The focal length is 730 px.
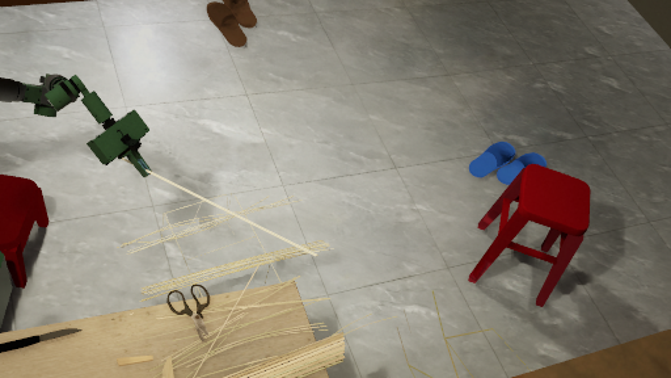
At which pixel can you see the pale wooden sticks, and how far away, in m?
(312, 362), 1.965 m

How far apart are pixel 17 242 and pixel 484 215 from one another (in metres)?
1.74

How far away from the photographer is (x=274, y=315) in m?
2.04

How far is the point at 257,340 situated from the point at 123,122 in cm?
68.8

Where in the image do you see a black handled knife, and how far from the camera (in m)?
(29, 341), 1.844 m

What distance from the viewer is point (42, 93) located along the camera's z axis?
6.961 feet

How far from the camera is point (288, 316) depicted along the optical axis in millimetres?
2062

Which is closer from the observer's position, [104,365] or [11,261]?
[104,365]

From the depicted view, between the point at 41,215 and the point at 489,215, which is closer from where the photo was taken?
the point at 41,215

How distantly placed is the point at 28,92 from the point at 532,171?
5.554ft

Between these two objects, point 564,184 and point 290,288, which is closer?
point 290,288

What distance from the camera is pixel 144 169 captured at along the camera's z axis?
197.4cm

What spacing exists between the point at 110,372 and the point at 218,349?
27.8 centimetres

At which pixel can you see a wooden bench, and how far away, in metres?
(70, 357), 1.856 metres

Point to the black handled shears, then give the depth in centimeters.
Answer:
[186, 311], 198.6 centimeters

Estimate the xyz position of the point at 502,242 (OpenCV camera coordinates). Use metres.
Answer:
(0.603, 0.191, 2.633)

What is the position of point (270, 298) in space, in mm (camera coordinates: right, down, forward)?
(-185, 313, 2087)

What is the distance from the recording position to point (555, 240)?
9.558ft

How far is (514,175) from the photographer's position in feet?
10.55

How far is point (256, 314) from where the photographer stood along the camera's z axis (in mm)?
2045

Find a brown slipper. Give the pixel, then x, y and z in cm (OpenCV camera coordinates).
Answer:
[222,13], at (-53.2, -82.1, 342.5)

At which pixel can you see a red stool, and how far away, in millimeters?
[560,205], 2553 millimeters

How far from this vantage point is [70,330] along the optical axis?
6.211 feet
